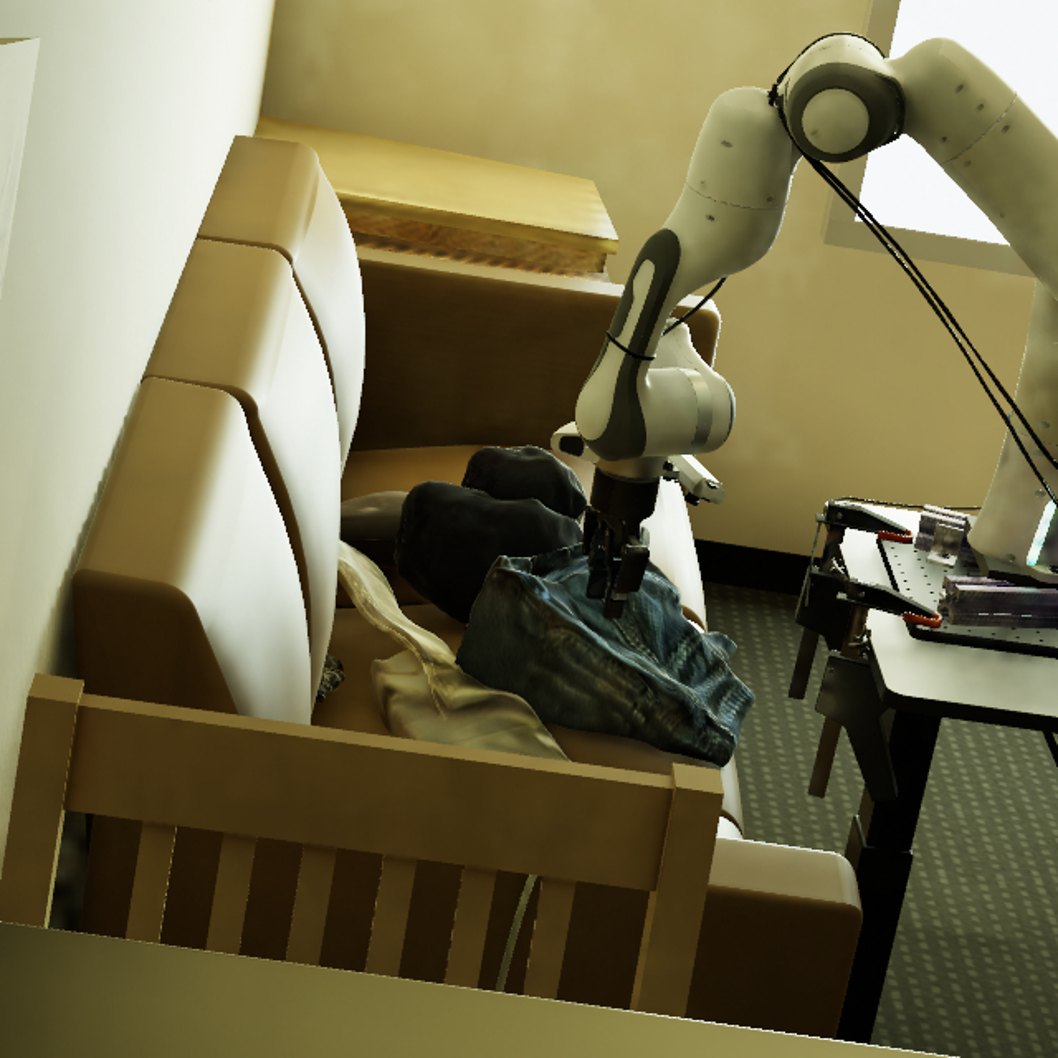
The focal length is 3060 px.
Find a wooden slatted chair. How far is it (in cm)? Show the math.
Location: (309, 772)
Opposite edges: (13, 796), (705, 894)
Span in pixels = √((705 - 13)² + (894 - 796)²) = 699 px
Physical span ≈ 45.9 cm
Depth = focal length × physical span / span in pixels = 3060 × 45.9 / 699 = 200.9 cm
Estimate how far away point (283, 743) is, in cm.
201.0
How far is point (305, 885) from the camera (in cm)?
202.4
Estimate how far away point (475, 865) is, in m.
2.025
